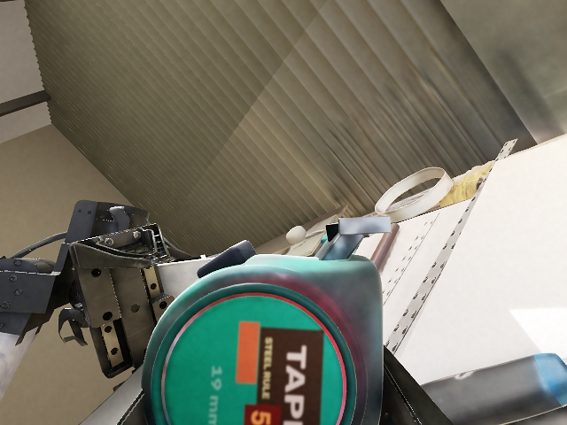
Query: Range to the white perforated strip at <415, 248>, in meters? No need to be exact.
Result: 0.46 meters
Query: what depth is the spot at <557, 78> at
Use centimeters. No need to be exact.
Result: 104 centimeters
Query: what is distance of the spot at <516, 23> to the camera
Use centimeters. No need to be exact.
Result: 101 centimeters
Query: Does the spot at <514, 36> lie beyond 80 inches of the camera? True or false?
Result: False
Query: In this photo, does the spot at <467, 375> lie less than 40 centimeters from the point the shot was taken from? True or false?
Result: True
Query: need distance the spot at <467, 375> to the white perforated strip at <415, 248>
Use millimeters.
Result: 262 millimeters
